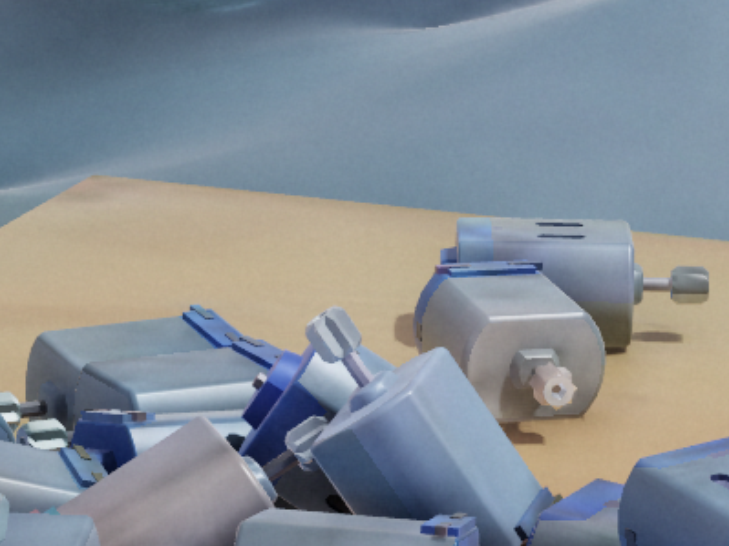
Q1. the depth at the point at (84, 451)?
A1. 57.1 centimeters

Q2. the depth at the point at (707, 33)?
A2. 79.4 centimeters

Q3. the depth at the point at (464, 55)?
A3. 81.2 centimeters

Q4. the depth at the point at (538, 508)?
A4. 54.7 centimeters

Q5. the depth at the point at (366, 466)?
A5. 54.0 centimeters

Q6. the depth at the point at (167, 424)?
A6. 57.2 centimeters

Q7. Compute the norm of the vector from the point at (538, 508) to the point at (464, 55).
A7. 27.2 centimeters

